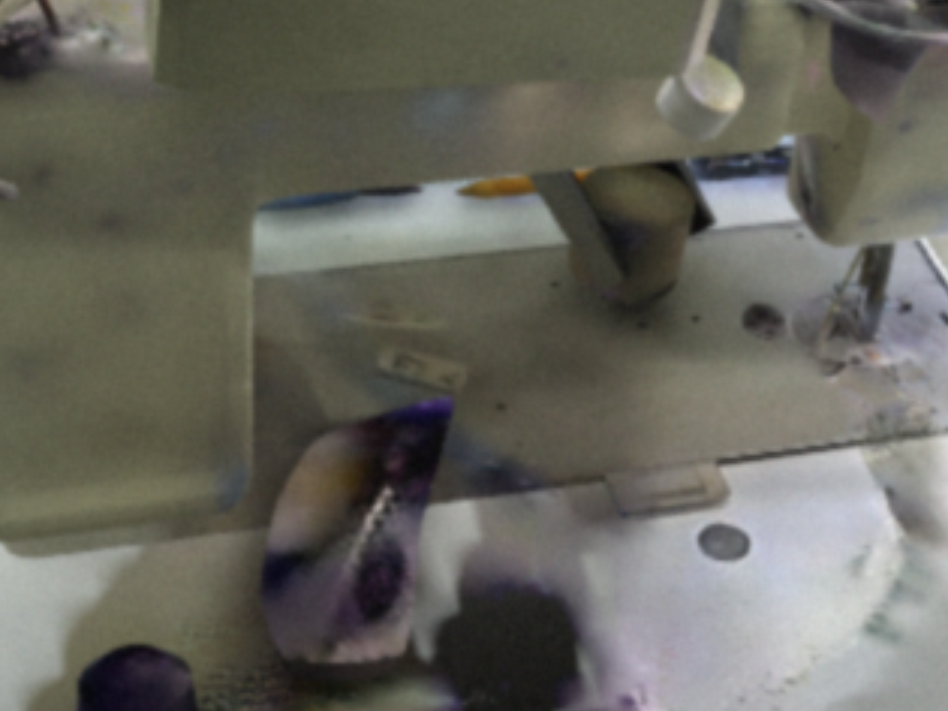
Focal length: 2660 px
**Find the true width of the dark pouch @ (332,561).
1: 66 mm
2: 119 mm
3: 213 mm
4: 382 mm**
1

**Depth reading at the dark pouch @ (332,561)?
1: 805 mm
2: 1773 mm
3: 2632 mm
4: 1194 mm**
4

